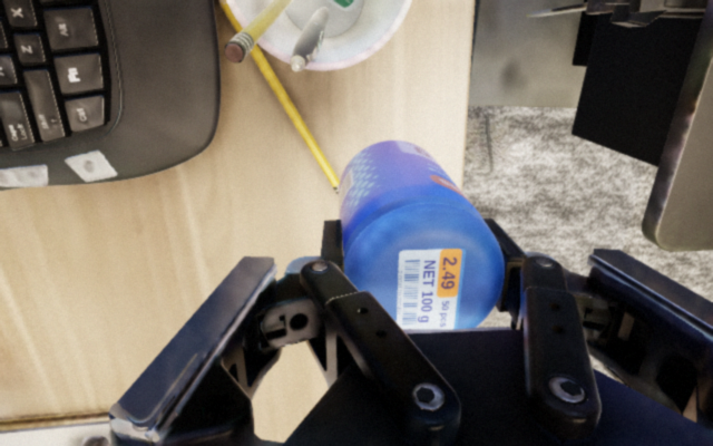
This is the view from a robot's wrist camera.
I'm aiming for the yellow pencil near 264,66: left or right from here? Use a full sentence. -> From the hand's current position, the yellow pencil near 264,66 is to the left.
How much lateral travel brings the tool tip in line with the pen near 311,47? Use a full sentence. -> The side-to-side move that centers the gripper on the pen near 311,47 is 3.9 cm left.
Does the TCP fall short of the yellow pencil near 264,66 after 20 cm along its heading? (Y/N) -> N
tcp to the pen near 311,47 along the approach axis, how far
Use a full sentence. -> Depth-wise, along the approach, the pen near 311,47 lies in front of the fingers by 4.7 cm.
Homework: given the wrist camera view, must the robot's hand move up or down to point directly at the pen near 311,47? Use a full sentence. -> From the wrist cam's viewpoint, getting the tool on the pen near 311,47 means going up.
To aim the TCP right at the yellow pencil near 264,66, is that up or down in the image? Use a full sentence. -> To line up on the yellow pencil near 264,66, the camera view shows the gripper should go up.
